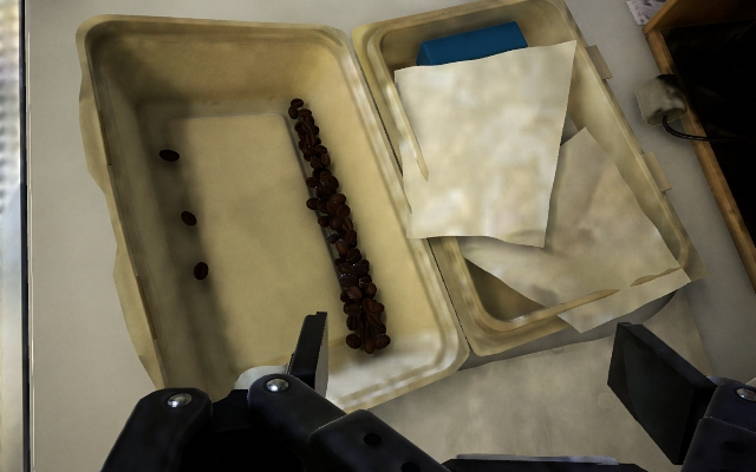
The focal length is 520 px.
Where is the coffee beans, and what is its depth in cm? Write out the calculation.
Pixel: (341, 227)
Edges: (330, 213), (344, 240)
Size in pixels = sqrt((344 - 330)**2 + (240 - 213)**2) = 30 px
Real size ~ 2.0 cm
Distance = focal length * real size / size in pixels = 520 * 2.0 / 30 = 34.7 cm
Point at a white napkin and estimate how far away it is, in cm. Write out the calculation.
Pixel: (516, 166)
Edges: (455, 62), (583, 331)
Size in pixels = sqrt((583 - 455)**2 + (331 - 62)**2) = 298 px
Real size ~ 18.8 cm
Distance = focal length * real size / size in pixels = 520 * 18.8 / 298 = 32.8 cm
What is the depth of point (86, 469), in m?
0.281
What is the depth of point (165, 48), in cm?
30.3
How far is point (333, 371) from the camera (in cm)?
30.1
